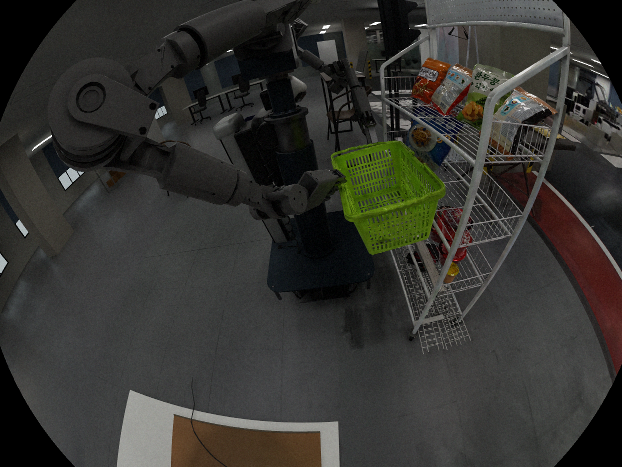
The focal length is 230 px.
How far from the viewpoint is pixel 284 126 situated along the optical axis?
0.724m

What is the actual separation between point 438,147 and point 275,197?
2.367 feet

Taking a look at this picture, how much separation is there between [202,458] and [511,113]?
5.665 feet

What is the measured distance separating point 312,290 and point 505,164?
6.165ft

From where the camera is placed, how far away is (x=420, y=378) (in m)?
0.823

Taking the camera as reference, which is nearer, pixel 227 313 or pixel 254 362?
pixel 254 362

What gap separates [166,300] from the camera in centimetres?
143.5

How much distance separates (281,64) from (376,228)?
527mm

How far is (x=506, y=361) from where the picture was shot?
2.367ft

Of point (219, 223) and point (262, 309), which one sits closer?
point (262, 309)

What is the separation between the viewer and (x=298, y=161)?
81.0cm

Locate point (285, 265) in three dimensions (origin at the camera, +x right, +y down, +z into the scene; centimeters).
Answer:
(-12.9, 16.3, 116.1)

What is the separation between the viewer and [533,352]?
0.679 meters

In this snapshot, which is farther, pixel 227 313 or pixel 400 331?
pixel 227 313

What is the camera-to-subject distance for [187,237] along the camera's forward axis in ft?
6.350

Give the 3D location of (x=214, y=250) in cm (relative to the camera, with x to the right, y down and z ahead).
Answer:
(-77.7, 13.2, 173.3)

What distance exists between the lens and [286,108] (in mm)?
702
